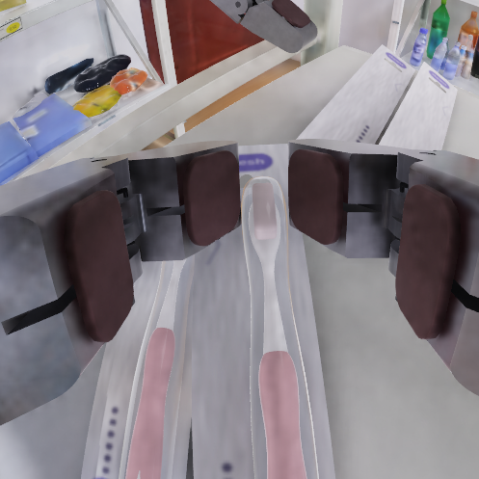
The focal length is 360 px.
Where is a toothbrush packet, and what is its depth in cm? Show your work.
Position in the image: (377, 89)
Opposite edges: (340, 90), (383, 129)
Apparent span = √((383 − 340)² + (129 − 90)²) = 58 px
True span ≈ 4.6 cm
Depth = focal length × true span ÷ apparent span = 360 × 4.6 ÷ 58 = 28.6 cm
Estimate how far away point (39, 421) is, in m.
0.123
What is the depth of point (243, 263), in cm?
14.3
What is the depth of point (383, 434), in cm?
12.7
